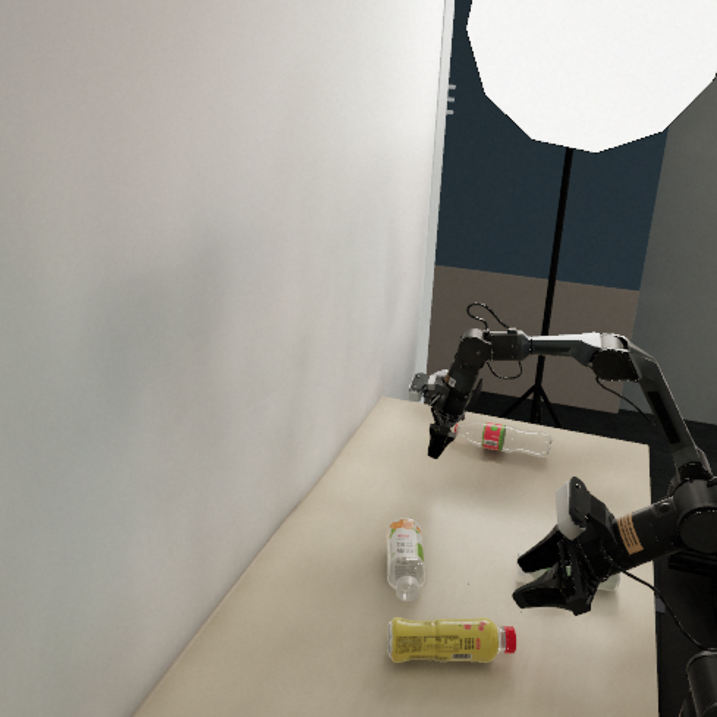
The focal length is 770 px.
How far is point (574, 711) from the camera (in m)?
1.097
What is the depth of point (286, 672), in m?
1.136
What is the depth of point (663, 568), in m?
1.526
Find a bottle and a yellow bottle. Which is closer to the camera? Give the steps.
Bottle: at (412, 560), depth ≈ 130.4 cm
Yellow bottle: at (458, 632), depth ≈ 115.0 cm
Comparison: 115.0 < 130.4
Closer: yellow bottle
